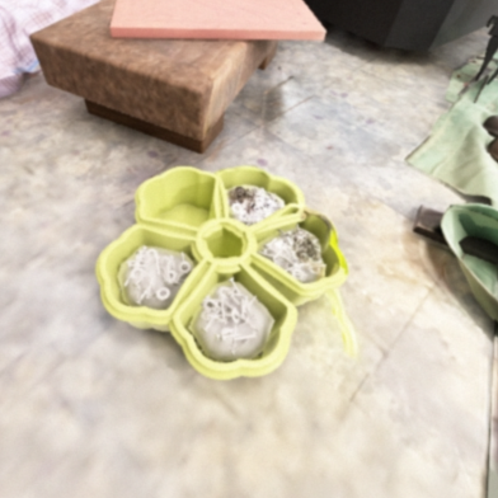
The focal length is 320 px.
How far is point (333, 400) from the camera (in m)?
0.274
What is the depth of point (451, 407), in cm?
27.6
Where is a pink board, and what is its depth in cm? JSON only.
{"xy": [214, 6], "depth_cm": 45.3}
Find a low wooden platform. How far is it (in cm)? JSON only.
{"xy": [193, 98], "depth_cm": 34.7}
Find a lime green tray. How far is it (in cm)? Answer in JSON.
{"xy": [189, 193], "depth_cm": 39.1}
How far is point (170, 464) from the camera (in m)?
0.242
